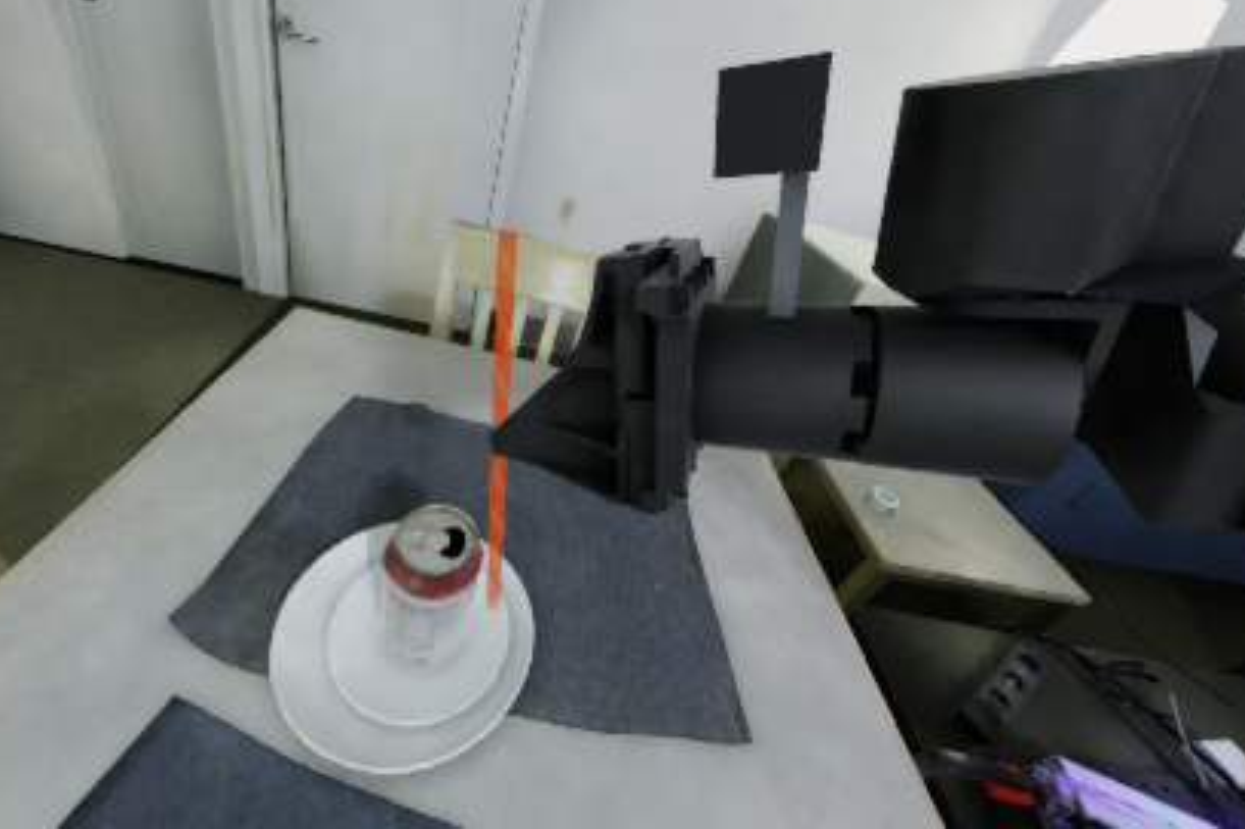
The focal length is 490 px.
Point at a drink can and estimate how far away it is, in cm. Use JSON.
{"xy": [442, 601], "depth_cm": 31.9}
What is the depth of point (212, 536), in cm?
43.1
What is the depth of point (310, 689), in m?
0.346
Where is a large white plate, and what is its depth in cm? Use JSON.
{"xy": [304, 708], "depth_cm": 33.2}
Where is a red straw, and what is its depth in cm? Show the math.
Pixel: (506, 350)
Edges: (499, 424), (507, 229)
Size in the image = √((507 − 499)² + (424 − 229)²) = 195 px
Physical size ≈ 9.3 cm
Distance from the camera = focal length × physical size ÷ size in the image = 490 × 9.3 ÷ 195 = 23.4 cm
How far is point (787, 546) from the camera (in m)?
0.604
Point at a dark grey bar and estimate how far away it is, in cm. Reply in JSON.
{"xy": [1007, 702], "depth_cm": 51.0}
